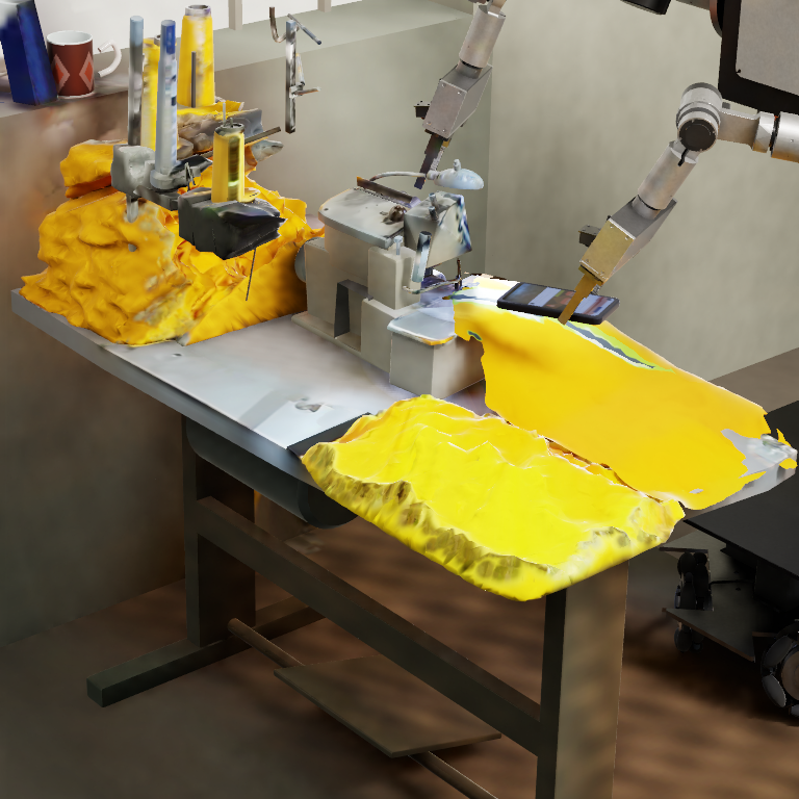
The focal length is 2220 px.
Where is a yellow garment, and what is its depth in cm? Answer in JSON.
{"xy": [661, 429], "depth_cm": 295.6}
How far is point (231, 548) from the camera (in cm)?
358.8
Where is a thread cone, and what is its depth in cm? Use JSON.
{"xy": [166, 125], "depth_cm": 307.8}
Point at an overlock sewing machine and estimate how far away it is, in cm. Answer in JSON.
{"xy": [366, 274], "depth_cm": 318.2}
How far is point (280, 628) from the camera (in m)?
3.859
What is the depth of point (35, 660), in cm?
378.6
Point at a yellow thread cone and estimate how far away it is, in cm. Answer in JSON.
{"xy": [192, 37], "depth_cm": 335.2}
